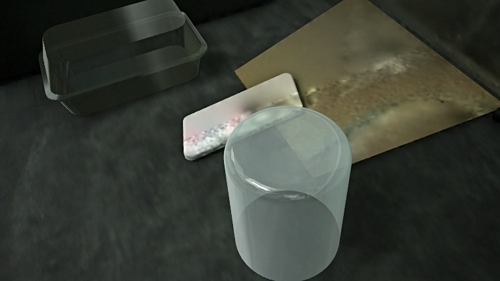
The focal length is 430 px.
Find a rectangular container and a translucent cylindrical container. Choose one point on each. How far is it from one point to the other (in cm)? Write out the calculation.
Rectangular container: at (94, 47), depth ≈ 35.1 cm
Translucent cylindrical container: at (293, 223), depth ≈ 21.7 cm
Gap in the image plane ≈ 18.8 cm
Depth gap = 35.1 − 21.7 = 13.4 cm
Straight-line distance = √(gap in the image plane² + depth gap²) = √(18.8² + 13.4²) = 23.1 cm
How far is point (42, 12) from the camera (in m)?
0.39
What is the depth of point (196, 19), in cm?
45.7
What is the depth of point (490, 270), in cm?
26.3
